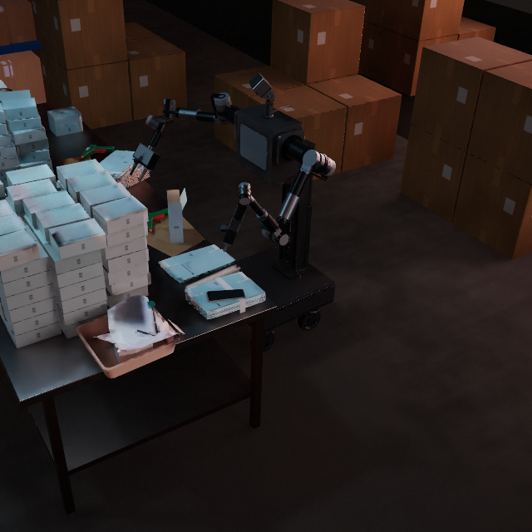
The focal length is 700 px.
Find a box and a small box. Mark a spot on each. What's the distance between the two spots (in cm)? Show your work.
Box: pixel (174, 209), depth ≈ 342.2 cm
Small box: pixel (39, 156), depth ≈ 395.7 cm
Offset in the image plane ≈ 90.8 cm
Depth offset = 395.7 - 342.2 = 53.5 cm
Distance = sqrt(offset in the image plane^2 + depth offset^2) = sqrt(90.8^2 + 53.5^2) = 105.4 cm
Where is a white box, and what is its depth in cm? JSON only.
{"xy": [134, 215], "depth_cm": 288.6}
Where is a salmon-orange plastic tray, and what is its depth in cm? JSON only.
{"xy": [148, 352], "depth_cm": 273.6}
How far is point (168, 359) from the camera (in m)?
3.599
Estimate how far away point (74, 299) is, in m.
2.823
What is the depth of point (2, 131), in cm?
377.3
